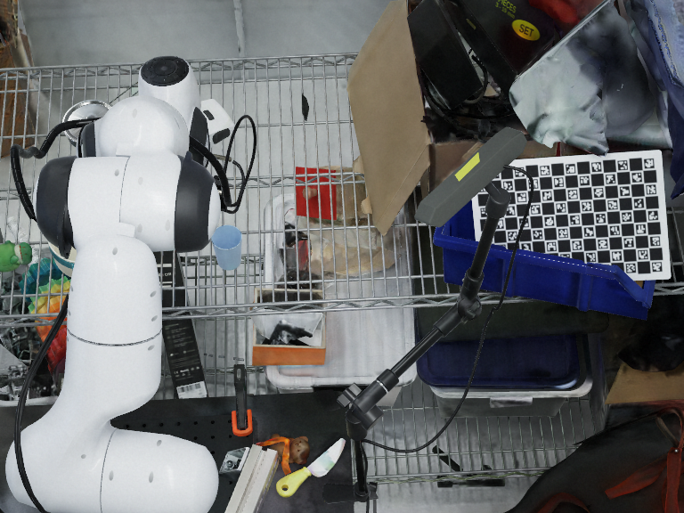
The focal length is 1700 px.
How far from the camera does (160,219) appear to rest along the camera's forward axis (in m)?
1.966

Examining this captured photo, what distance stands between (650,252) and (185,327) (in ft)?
3.315

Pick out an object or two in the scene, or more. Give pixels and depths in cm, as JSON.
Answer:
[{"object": "pale grey cloth", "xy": [582, 99], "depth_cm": 256.0}, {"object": "blue plastic bin", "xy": [569, 272], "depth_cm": 259.8}]

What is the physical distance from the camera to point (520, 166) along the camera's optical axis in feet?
8.650

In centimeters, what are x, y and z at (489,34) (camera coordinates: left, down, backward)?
(-23.2, -35.0, -267.9)

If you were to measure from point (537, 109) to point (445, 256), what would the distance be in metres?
0.272

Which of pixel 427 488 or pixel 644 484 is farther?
pixel 427 488

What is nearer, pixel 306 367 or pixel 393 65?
pixel 393 65

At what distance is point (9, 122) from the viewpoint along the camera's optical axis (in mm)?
3760

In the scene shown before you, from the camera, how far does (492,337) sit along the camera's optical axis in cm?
311.4

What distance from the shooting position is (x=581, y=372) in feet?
10.177

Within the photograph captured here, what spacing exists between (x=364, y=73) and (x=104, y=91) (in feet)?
3.909

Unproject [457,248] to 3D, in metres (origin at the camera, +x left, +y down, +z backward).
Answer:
(-0.176, -0.013, -2.602)

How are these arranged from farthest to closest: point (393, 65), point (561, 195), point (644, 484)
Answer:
point (644, 484), point (393, 65), point (561, 195)

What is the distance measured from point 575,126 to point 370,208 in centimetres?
40.3

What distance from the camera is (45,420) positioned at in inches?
79.34

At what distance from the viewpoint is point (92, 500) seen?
6.579 feet

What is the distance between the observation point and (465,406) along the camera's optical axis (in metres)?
3.193
